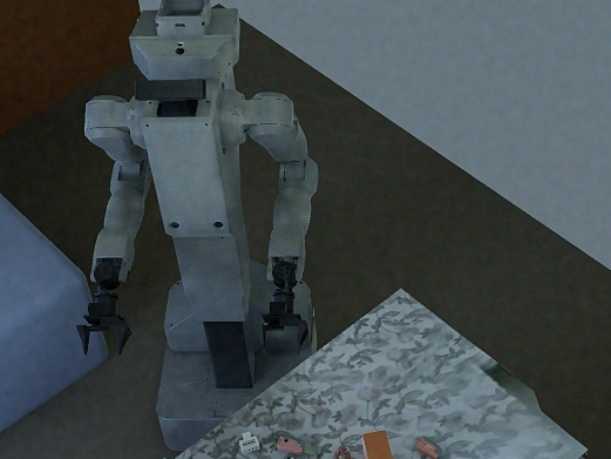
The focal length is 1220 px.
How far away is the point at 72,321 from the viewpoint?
4153 millimetres

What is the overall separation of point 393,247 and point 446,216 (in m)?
0.263

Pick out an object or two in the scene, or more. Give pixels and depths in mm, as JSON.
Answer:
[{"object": "pink green toy", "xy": [299, 444], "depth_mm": 3254}]

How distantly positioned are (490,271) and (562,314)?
324 millimetres

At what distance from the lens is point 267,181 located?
5014mm

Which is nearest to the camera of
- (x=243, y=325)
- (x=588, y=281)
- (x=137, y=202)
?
(x=137, y=202)

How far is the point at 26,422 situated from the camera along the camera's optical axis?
4281 mm

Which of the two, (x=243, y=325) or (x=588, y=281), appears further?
(x=588, y=281)

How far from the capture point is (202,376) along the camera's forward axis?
4.061m

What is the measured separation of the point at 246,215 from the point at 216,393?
3.489 ft

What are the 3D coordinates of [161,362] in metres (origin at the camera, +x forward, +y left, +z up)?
(4.419, 0.523, -0.480)

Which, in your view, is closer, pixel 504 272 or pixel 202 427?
pixel 202 427

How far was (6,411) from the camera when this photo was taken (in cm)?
417.3

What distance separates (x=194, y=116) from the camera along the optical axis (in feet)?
10.015

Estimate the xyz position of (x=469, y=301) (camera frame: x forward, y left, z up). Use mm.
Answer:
(4514, -611, -266)

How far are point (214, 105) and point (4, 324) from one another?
51.52 inches

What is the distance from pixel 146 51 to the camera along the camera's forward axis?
3.123 meters

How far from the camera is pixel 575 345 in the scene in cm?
434.2
